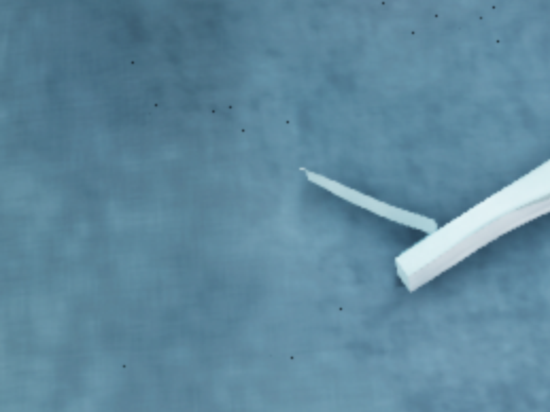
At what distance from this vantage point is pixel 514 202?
48.6 centimetres

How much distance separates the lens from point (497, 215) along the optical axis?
48.5cm

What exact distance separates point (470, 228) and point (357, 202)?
4.6 cm

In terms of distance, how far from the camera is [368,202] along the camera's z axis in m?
0.503

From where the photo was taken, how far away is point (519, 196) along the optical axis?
486mm

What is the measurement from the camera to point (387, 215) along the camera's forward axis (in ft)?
1.660

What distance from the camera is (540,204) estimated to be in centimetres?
49.3

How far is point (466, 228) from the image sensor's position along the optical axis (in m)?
0.485

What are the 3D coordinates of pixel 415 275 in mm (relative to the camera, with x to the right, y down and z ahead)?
(48, 24, 485)

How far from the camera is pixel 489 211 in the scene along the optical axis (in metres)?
0.486

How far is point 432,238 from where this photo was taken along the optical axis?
0.485 meters

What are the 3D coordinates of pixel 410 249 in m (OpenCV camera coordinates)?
(0.047, 0.015, 0.485)

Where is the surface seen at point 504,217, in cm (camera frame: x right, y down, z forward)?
(7.9, 0.4, 48.7)
